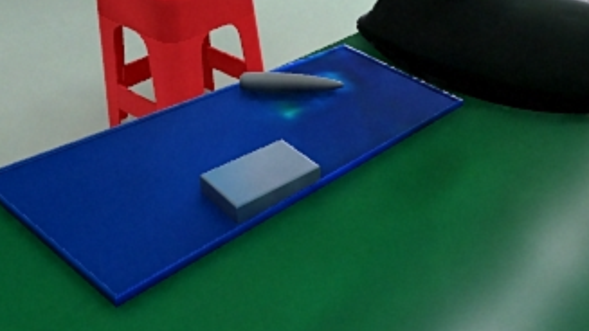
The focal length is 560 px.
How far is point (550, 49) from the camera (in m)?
0.452
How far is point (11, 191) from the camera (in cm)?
34.4
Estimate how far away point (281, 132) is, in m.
0.413
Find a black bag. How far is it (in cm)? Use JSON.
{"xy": [544, 56], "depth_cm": 45.2}
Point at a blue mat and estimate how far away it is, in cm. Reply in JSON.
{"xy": [125, 214], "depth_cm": 33.3}
